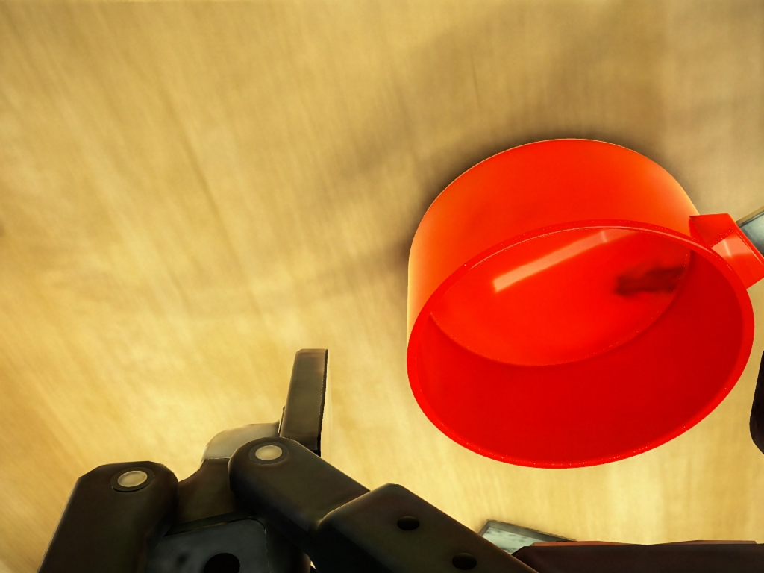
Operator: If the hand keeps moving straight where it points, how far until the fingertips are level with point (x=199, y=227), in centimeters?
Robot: 2.7
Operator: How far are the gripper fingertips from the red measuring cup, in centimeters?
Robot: 4.2
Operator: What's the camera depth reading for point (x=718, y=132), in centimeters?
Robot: 17.2
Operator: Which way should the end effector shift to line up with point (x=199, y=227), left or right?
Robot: left
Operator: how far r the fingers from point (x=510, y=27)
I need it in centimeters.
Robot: 7.2
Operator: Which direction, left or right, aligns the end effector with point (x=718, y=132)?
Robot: right
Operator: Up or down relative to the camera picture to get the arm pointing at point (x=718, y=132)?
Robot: up
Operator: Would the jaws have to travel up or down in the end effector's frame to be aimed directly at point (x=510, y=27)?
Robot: up
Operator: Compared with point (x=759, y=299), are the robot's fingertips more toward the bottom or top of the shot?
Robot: bottom
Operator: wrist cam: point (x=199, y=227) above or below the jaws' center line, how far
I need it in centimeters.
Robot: up by 2.4
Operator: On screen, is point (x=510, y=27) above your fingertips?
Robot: yes
